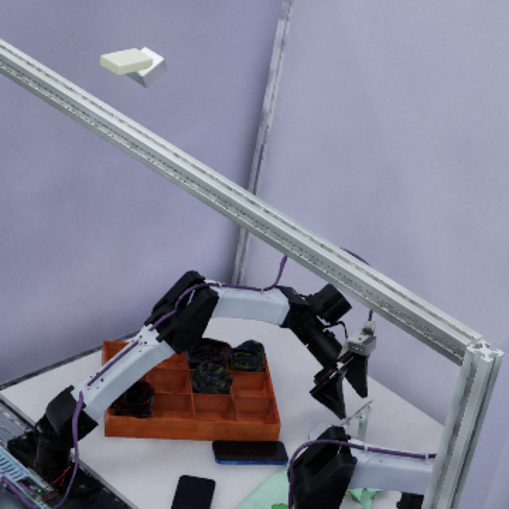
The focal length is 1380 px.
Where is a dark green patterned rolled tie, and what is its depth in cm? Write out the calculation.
Location: (204, 379)
Edges: (189, 378), (232, 378)
Span in pixels = 232 - 189 = 43 px
Physical span ≈ 8.8 cm
Depth = focal length × physical span / span in pixels = 1380 × 8.8 / 43 = 282.4 cm
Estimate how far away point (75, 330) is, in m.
2.941
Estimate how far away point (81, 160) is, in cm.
271.1
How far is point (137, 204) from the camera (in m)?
2.894
